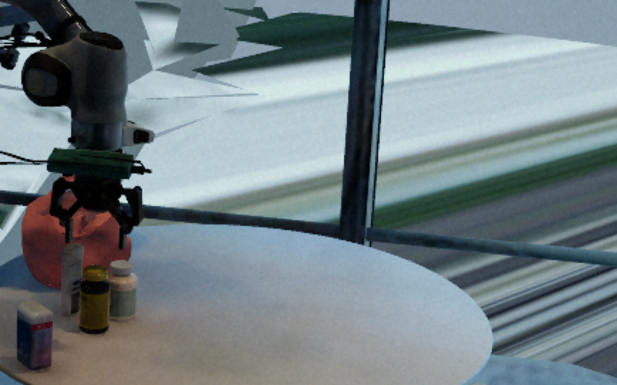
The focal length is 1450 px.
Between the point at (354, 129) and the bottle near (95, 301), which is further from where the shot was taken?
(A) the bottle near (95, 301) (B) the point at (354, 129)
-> (B) the point at (354, 129)
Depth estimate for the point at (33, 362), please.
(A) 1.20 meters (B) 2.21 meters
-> (B) 2.21 meters
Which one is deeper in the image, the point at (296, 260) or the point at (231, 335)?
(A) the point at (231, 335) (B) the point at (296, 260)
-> (B) the point at (296, 260)
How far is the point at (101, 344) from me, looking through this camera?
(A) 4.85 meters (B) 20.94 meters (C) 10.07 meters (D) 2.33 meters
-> (D) 2.33 meters
